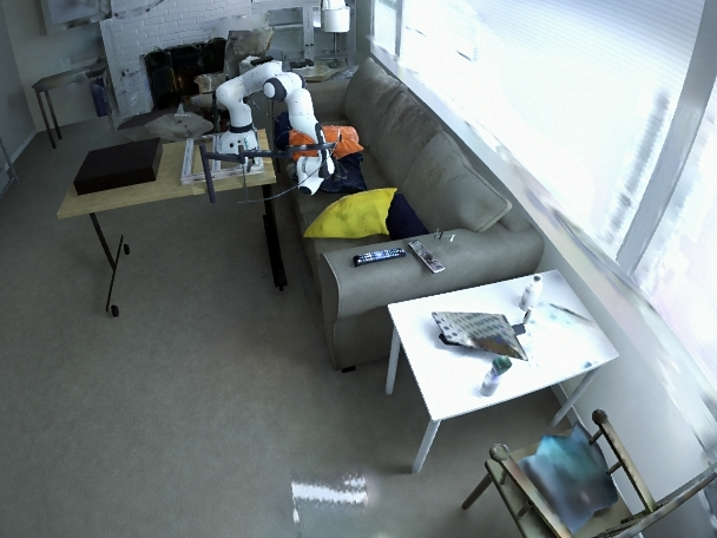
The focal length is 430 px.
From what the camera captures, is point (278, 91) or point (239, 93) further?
point (239, 93)

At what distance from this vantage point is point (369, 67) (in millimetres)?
2894

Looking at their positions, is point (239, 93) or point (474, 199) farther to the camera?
point (239, 93)

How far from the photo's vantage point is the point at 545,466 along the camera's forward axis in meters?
1.166

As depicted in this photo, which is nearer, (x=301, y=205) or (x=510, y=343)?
(x=510, y=343)

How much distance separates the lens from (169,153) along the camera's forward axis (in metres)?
2.220

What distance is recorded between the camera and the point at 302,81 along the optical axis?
1797mm

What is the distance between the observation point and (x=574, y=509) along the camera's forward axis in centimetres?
106.1

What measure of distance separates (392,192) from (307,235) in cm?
48.3

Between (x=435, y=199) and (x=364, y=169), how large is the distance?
31.70 inches

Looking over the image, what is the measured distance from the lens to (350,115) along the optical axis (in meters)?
2.951

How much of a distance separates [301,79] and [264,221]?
1.237 m

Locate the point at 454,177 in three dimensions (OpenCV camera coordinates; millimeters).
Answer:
(443, -417, 1900)

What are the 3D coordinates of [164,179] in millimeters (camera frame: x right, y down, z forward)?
(-1000, -450, 2013)

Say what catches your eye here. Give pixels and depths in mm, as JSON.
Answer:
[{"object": "cushion", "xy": [372, 106], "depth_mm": 2707}, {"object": "yellow pillow", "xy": [355, 212], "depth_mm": 2046}]

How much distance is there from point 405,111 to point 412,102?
79 mm

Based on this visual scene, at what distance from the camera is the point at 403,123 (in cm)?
237.0

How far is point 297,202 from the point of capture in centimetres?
240.6
